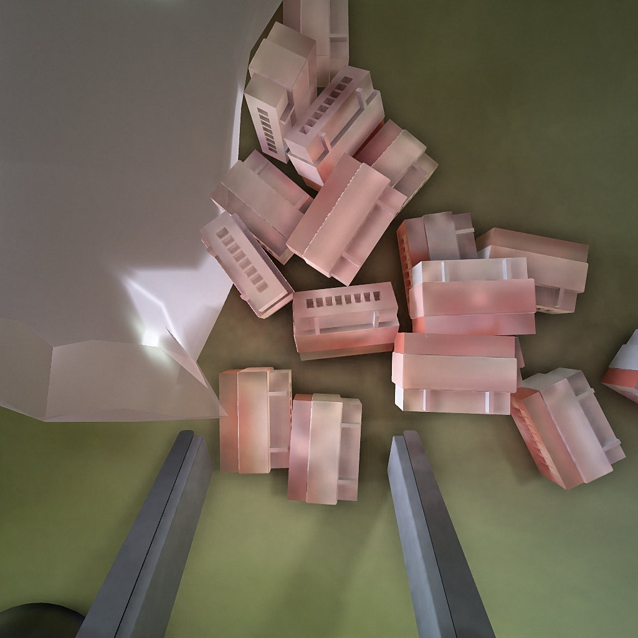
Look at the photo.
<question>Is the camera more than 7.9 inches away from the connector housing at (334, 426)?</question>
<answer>no</answer>
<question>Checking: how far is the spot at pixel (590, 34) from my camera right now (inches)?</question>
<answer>Looks like 4.8 inches.</answer>
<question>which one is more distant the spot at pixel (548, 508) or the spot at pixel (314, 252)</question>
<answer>The more distant is the spot at pixel (548, 508).</answer>
